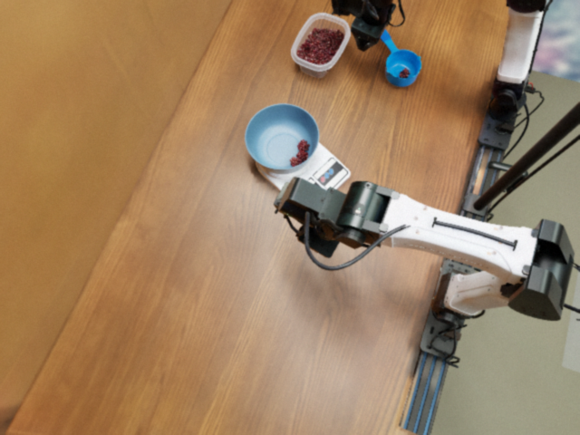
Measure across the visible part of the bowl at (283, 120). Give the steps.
Physical size ≈ 16.4 cm
Edges: (257, 162), (307, 112)
Apparent size = sqrt((307 - 257)^2 + (162 - 112)^2) = 71 px
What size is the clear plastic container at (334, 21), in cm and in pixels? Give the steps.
Physical size ≈ 15.8 cm
Edges: (303, 71), (336, 16)
Apparent size = sqrt((336 - 303)^2 + (71 - 16)^2) = 64 px
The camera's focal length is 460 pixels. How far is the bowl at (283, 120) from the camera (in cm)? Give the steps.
Depth = focal length * physical size / apparent size = 460 * 16.4 / 71 = 106.3 cm
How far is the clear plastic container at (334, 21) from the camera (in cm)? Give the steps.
Depth = focal length * physical size / apparent size = 460 * 15.8 / 64 = 113.6 cm
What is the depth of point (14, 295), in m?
0.84
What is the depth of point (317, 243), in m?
0.78
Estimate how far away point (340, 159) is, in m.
1.12
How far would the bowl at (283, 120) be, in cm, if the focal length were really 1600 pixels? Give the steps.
Depth = focal length * physical size / apparent size = 1600 * 16.4 / 71 = 369.6 cm
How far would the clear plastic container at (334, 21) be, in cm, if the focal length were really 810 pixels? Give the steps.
Depth = focal length * physical size / apparent size = 810 * 15.8 / 64 = 200.0 cm
